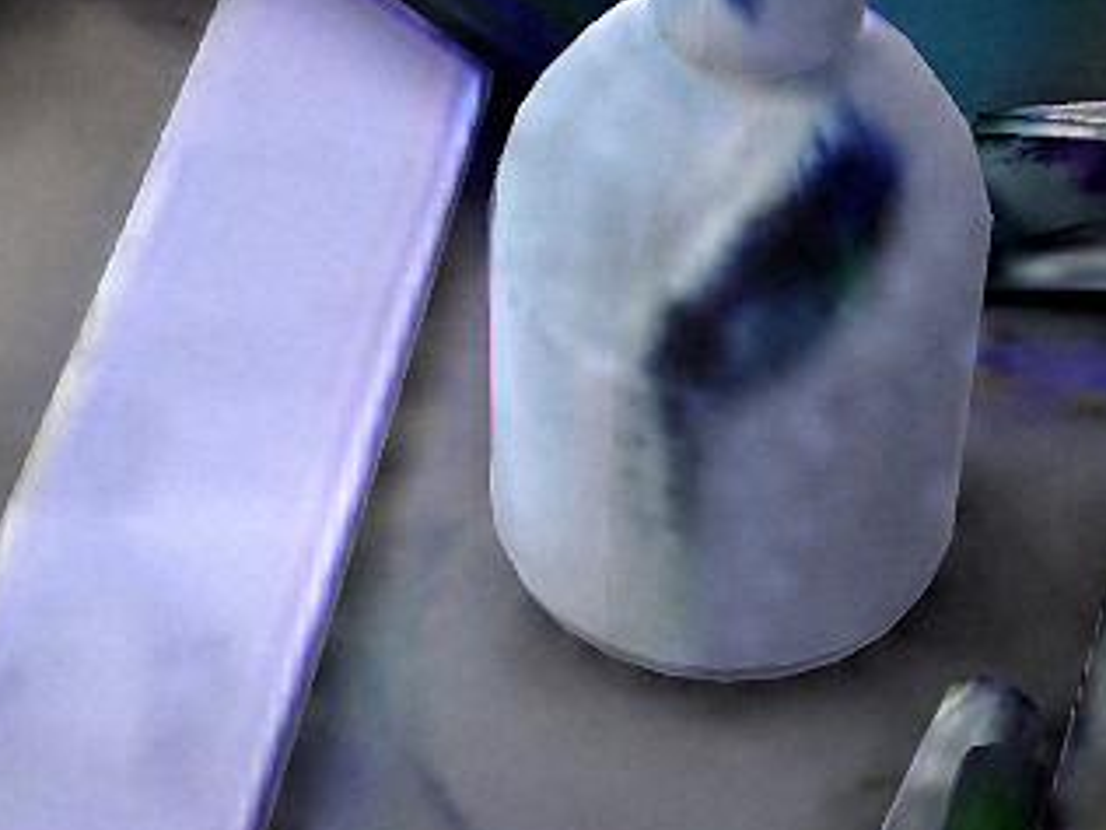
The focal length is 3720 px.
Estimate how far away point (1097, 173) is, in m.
0.376
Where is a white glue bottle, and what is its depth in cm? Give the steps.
Location: (740, 120)
Edge pixels: (490, 222), (990, 222)
Size in the image = 990 − 490 = 500 px
Physical size ≈ 4.2 cm
Distance from the camera = focal length × physical size / size in the image = 3720 × 4.2 / 500 = 31.2 cm
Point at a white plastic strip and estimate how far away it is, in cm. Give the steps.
Location: (194, 358)
Edge pixels: (7, 507), (335, 606)
Size in the image = √((335 − 7)² + (606 − 507)²) = 343 px
Physical size ≈ 3.2 cm
Distance from the camera = focal length × physical size / size in the image = 3720 × 3.2 / 343 = 34.7 cm
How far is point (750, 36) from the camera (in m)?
0.294
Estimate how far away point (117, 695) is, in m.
0.322
